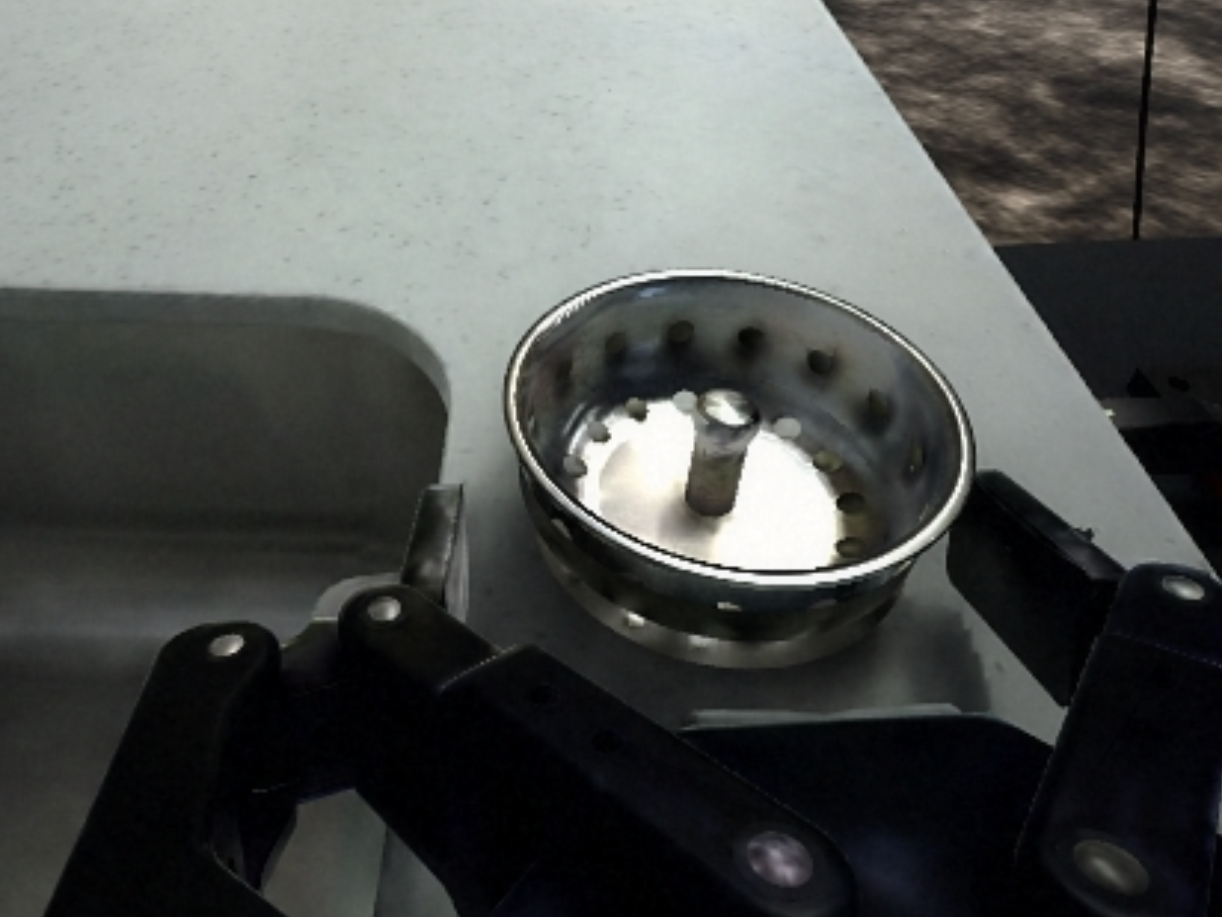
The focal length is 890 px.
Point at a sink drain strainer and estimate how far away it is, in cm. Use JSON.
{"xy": [648, 470], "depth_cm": 18.1}
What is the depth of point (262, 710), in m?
0.100
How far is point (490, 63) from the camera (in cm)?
36.2
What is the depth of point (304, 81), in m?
0.346
